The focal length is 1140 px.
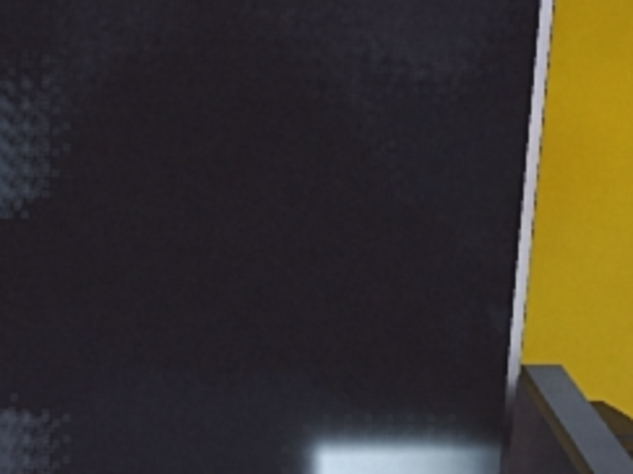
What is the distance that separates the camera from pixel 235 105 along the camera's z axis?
0.423ft

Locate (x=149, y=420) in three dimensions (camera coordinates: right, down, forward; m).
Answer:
(-0.021, 0.023, 0.139)

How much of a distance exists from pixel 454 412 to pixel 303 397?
0.063ft

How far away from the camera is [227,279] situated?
0.442 feet

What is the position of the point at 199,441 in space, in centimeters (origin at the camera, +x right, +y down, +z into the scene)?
(-1.5, 2.5, 14.0)

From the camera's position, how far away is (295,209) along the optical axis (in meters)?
0.133

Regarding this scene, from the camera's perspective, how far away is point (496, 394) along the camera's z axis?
142 millimetres

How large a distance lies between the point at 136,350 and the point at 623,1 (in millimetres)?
104

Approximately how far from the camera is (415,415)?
0.142m

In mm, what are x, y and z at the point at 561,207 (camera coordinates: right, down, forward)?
(42, -5, 199)

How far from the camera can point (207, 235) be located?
133mm

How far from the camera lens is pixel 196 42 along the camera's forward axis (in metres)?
0.127

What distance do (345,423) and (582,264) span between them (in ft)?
0.253

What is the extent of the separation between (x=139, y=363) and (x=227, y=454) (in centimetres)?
1.6

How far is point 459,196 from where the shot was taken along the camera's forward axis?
134mm

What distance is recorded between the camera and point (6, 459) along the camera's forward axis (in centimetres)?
13.9

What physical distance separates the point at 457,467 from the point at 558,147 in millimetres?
72
